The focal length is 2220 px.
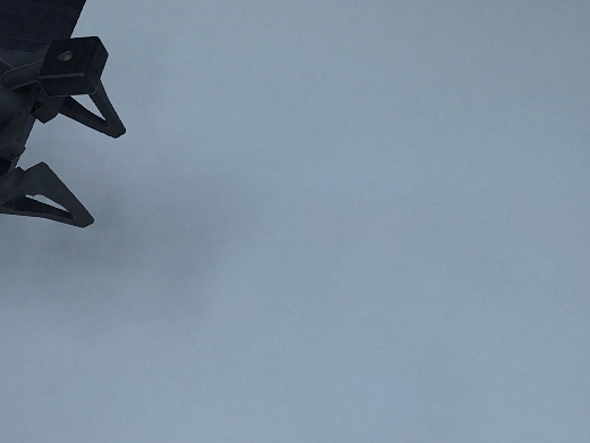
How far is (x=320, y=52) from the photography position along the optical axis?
206.7cm

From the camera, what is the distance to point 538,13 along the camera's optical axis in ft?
7.000

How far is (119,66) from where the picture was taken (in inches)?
80.11

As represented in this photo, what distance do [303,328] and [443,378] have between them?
121 millimetres

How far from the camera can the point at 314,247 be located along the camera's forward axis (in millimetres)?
1867

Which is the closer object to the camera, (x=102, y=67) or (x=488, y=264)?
(x=102, y=67)

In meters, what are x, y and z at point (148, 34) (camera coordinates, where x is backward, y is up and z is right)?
(-2.073, 0.174, -0.137)

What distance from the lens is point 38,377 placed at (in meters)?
1.735

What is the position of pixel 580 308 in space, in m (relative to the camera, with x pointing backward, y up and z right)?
(-1.829, -0.071, 0.235)

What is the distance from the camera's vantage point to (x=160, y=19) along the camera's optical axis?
209.1 cm

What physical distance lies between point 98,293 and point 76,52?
24.5cm

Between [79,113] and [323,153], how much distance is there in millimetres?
268

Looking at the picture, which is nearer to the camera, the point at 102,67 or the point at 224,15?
the point at 102,67

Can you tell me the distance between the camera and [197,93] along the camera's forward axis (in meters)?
2.012

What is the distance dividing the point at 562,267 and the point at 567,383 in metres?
0.136

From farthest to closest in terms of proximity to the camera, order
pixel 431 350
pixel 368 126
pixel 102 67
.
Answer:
pixel 368 126 > pixel 431 350 > pixel 102 67

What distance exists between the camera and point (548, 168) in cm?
196.1

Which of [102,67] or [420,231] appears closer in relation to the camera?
[102,67]

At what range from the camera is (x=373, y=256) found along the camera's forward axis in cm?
186.2

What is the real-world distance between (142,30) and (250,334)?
0.413 meters

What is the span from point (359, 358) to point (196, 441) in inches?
6.24

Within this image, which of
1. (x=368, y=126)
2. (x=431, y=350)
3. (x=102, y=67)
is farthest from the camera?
(x=368, y=126)

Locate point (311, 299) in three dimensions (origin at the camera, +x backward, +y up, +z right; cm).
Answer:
(-181.9, -6.4, 1.3)
